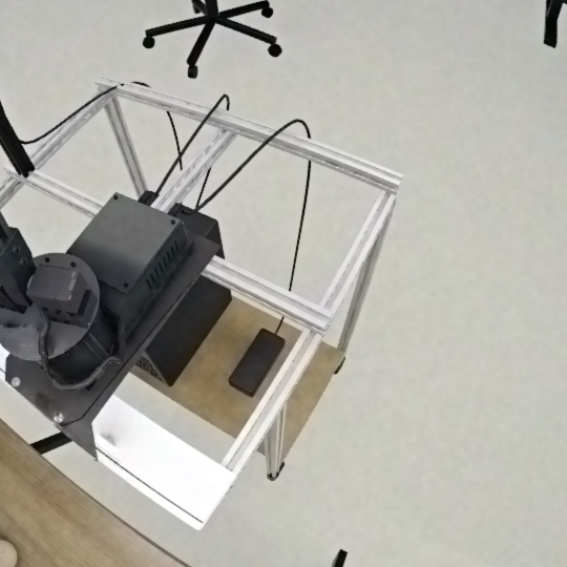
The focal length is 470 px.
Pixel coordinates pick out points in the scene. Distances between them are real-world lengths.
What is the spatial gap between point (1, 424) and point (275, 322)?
711mm

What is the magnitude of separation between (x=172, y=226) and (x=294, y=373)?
0.186 metres

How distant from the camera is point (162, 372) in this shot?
0.879 metres

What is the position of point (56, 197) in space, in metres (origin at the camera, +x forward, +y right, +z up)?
(0.556, -0.295, 0.112)

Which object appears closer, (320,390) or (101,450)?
(101,450)

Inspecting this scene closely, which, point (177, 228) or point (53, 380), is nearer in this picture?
point (53, 380)

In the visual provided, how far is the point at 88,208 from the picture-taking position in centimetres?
53.0

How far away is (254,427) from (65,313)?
0.207 metres

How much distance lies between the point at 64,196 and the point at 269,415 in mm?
368

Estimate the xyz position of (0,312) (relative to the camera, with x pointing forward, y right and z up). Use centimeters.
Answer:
(35.5, -24.4, -2.7)

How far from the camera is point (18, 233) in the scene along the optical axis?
29.3 cm

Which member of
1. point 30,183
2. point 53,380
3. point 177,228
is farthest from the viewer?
point 30,183

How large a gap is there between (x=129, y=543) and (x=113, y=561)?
0.022 m

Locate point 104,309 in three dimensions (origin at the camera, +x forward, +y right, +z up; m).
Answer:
(0.394, -0.158, -0.024)

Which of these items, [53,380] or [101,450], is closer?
[53,380]

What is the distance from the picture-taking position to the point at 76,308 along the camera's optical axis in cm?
32.5

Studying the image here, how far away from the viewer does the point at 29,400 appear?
1.325 feet

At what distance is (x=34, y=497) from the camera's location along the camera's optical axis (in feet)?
1.153

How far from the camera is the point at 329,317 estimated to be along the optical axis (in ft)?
1.520

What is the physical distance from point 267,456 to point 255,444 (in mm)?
338

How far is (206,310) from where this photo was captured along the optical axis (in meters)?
0.947

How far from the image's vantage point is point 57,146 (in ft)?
2.080

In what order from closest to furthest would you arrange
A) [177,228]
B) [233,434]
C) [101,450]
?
[101,450], [177,228], [233,434]
